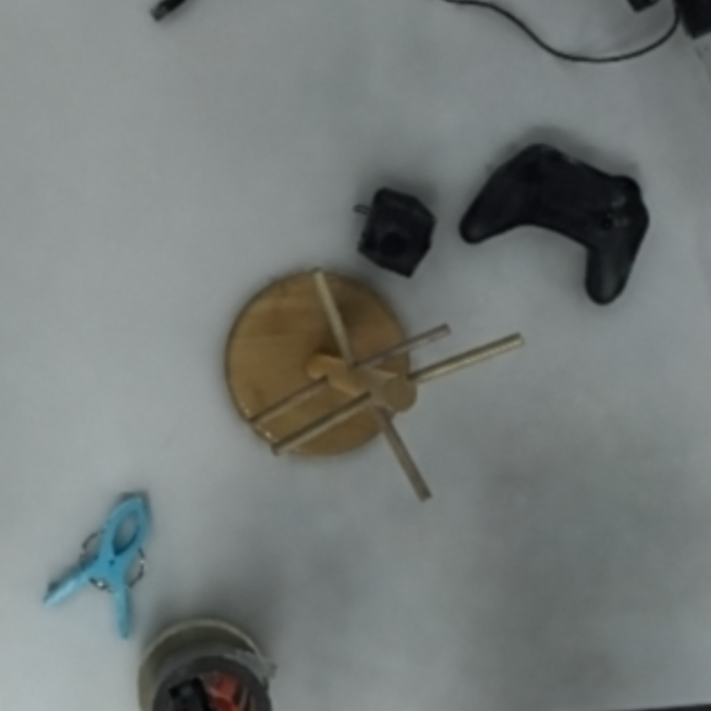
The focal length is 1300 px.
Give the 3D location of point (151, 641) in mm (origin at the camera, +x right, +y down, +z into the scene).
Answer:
(-183, 256, 1158)

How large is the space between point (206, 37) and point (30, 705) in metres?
0.616

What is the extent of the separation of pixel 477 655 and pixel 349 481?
0.195 m

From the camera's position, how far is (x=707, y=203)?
1228 millimetres

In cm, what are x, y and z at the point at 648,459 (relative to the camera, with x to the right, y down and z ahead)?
(25.9, 9.3, 122.9)

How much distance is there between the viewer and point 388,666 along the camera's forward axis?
47.10 inches

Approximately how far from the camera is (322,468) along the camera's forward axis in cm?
117.8

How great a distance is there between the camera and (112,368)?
3.742 ft

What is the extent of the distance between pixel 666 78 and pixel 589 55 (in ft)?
0.239

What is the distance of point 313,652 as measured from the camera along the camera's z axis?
3.884 feet

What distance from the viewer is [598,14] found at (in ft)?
3.944

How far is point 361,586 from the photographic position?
1.189m

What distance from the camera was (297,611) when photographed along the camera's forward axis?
118.0 centimetres
